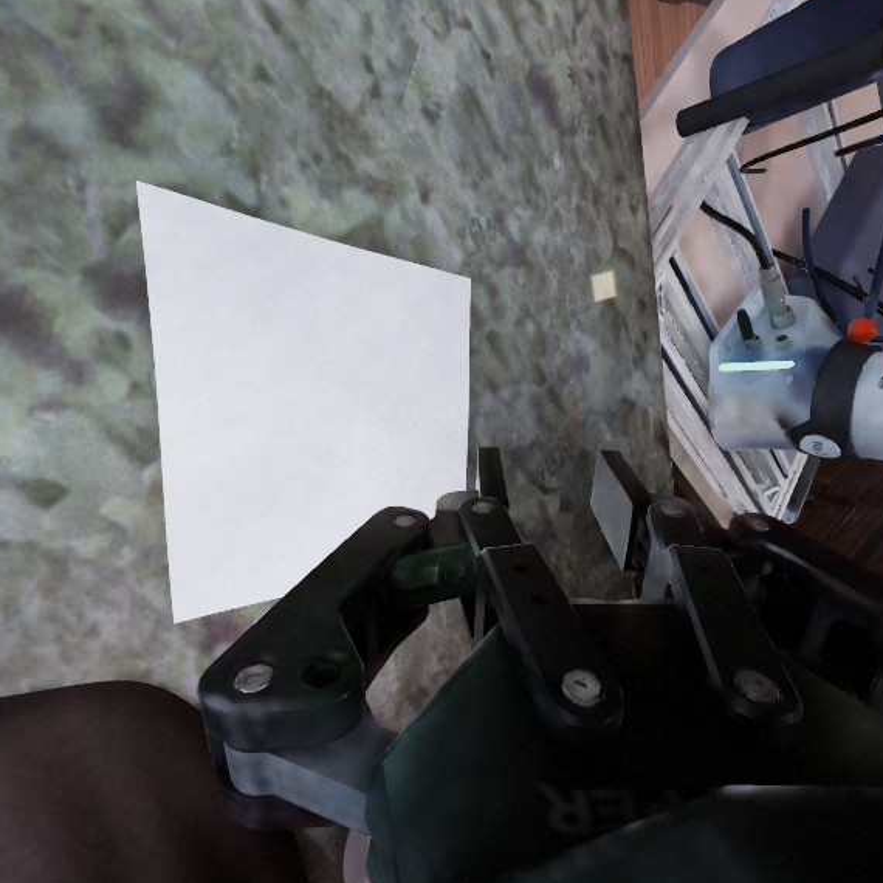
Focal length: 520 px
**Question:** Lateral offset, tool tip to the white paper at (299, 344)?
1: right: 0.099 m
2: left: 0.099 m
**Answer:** 2: left: 0.099 m

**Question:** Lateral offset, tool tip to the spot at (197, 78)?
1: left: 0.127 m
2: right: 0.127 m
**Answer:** 1: left: 0.127 m

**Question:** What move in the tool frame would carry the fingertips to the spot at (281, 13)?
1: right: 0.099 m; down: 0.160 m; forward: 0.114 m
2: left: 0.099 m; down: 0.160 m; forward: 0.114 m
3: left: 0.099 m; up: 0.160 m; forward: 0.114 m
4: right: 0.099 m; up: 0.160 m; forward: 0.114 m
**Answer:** 3: left: 0.099 m; up: 0.160 m; forward: 0.114 m

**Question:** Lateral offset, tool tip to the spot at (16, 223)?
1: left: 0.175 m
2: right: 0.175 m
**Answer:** 1: left: 0.175 m

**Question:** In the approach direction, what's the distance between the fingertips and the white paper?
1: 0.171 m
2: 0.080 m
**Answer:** 2: 0.080 m

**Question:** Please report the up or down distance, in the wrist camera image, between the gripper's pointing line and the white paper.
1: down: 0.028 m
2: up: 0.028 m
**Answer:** 2: up: 0.028 m

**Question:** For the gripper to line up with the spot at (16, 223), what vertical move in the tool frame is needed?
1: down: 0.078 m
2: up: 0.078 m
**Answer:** 2: up: 0.078 m

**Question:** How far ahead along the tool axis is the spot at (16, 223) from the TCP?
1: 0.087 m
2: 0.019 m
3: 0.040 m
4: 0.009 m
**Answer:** 3: 0.040 m

